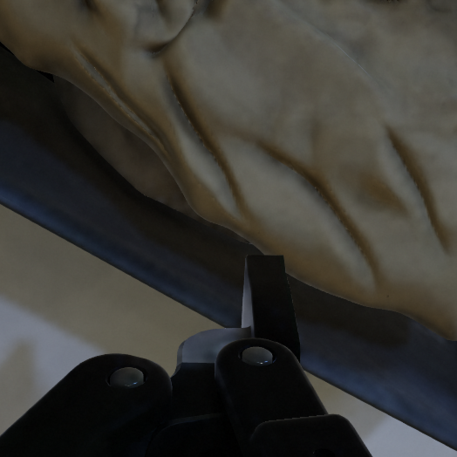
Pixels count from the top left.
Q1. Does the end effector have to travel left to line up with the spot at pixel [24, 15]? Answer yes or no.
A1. yes

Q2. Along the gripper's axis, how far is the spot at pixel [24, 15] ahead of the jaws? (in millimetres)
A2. It's 89 millimetres.

